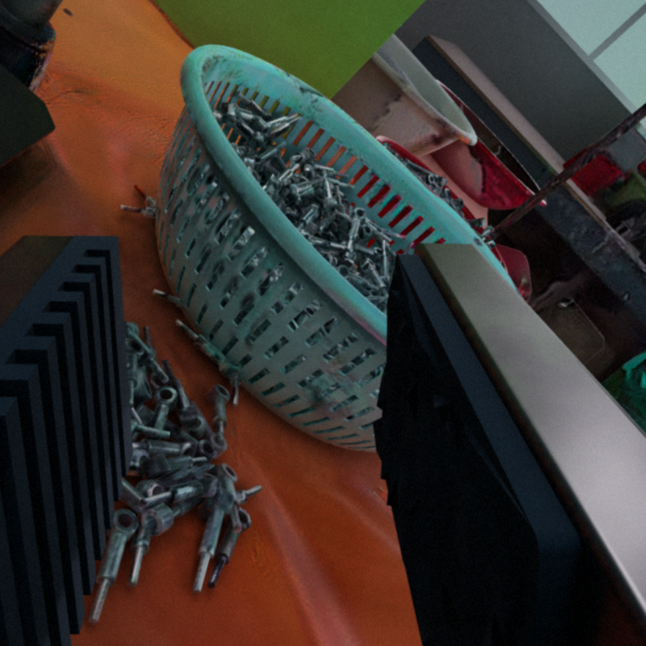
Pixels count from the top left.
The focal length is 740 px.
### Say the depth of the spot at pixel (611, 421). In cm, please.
approx. 4.2 cm

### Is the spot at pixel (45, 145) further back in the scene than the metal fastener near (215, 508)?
yes

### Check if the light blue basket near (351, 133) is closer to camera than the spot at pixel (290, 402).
no

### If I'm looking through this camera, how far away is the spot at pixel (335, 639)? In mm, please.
approx. 320 mm

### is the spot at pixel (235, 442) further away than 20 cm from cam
yes

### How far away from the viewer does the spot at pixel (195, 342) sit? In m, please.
approx. 0.381 m

